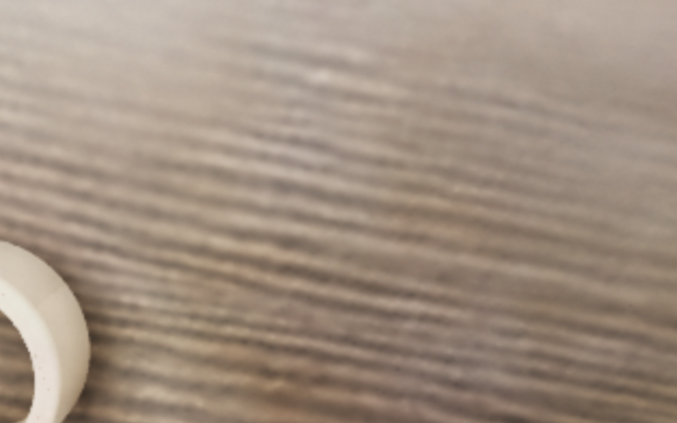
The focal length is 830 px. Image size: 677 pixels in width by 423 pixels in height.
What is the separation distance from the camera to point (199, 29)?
5.53 inches

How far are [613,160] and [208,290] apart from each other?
7.5cm

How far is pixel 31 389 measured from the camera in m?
0.153

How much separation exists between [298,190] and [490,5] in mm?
45

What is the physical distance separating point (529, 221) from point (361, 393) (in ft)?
0.143

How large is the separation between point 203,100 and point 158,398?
5.5cm

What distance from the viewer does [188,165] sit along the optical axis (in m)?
0.145

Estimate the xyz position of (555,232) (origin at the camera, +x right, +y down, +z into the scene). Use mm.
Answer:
(38, 4, 146)

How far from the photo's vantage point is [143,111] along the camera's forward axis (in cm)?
14.3

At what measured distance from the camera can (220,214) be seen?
146 mm

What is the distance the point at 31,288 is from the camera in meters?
0.137

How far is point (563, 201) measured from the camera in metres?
0.145

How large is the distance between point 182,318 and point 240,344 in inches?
0.45

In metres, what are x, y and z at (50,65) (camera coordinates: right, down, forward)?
(-0.049, -0.025, 0.142)

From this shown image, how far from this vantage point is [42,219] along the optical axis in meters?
0.147

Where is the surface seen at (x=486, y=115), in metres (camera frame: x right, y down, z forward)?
(0.025, -0.016, 0.142)

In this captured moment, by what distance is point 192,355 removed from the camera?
0.151 meters
